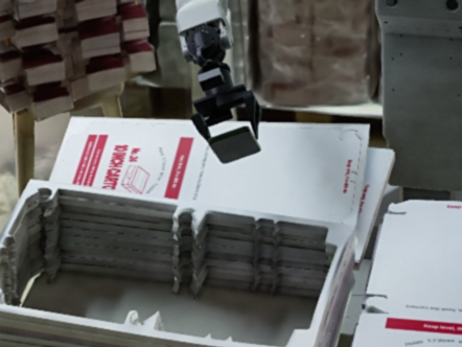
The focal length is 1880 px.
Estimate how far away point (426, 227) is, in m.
3.51
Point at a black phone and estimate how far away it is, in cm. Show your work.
Location: (229, 146)
Opposite edges: (213, 152), (254, 137)
Size in the image = √((254 - 213)² + (152 - 137)²) = 44 px
True size ≈ 8.1 cm
Depth = focal length · true size / size in the image = 1880 · 8.1 / 44 = 346.1 cm
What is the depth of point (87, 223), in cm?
366.7
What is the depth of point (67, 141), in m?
4.03
